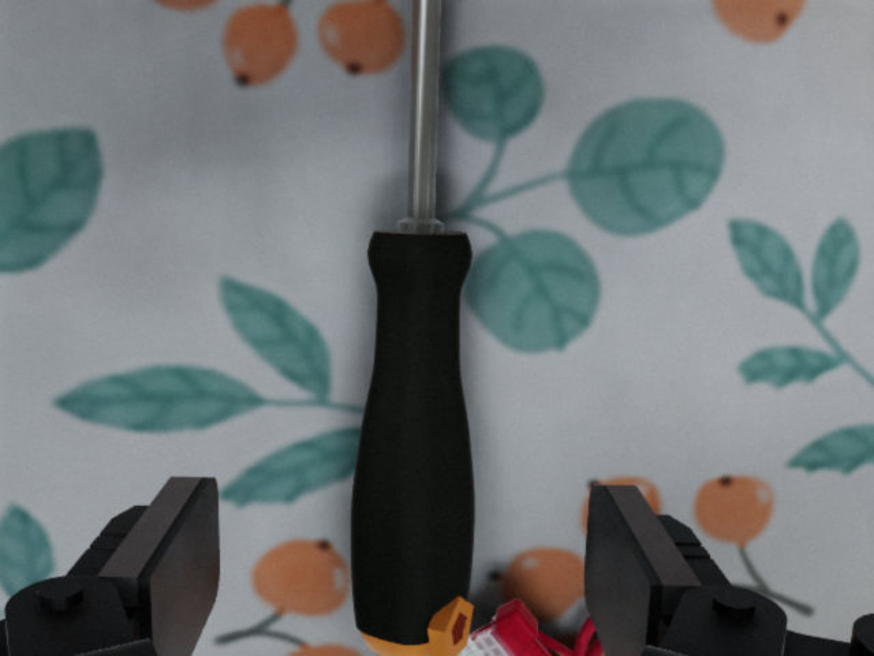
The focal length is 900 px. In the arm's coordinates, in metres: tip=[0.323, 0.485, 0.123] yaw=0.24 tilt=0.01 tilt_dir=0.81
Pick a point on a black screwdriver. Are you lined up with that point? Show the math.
Black screwdriver: at (422, 290)
Going straight down, the gripper lands at: (404, 451)
Gap right in the image ≈ 0.003 m
Gap up in the image ≈ 0.034 m
Image right, in the arm's axes = (cos(yaw), sin(yaw)) = (cos(0.24), sin(0.24)) = (0.971, 0.238)
Image up, in the arm's axes = (-sin(yaw), cos(yaw)) = (-0.238, 0.971)
Move = gap right × image right + gap up × image up = 0.003 × (0.971, 0.238) + 0.034 × (-0.238, 0.971) = (-0.005, 0.034) m
Goal = tip + move = (0.323, 0.485) + (-0.005, 0.034) = (0.318, 0.519) m
Length of the move = √((-0.005)² + 0.034²) = 0.034 m
Lined up (within 0.02 m)? 0.034 ≥ 0.02, so no
